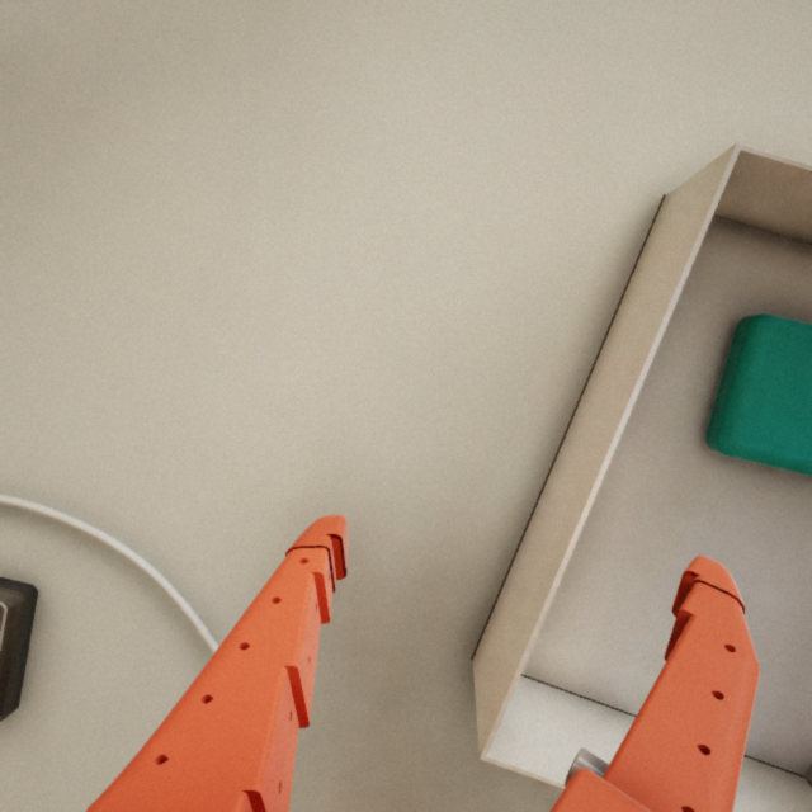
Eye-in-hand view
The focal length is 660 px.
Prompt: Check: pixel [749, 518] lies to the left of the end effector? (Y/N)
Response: N

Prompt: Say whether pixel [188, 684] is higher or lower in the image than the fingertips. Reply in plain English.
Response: Pixel [188, 684] is lower in the image.

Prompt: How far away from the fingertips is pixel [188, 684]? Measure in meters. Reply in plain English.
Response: Pixel [188, 684] is located 0.131 m from the end effector's fingertips.

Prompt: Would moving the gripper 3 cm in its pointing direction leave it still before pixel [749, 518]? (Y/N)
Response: Y

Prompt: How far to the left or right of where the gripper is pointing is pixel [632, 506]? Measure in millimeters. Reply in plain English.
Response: Centering the tool tip on pixel [632, 506] calls for a sideways translation of 69 mm right.

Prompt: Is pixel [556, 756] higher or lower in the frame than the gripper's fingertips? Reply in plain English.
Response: In the frame, pixel [556, 756] appears lower than the gripper's fingertips.

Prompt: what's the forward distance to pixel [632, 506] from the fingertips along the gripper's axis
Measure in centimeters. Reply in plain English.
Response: Moving straight along its axis, the tool tip reaches the level of pixel [632, 506] after 5.2 cm.

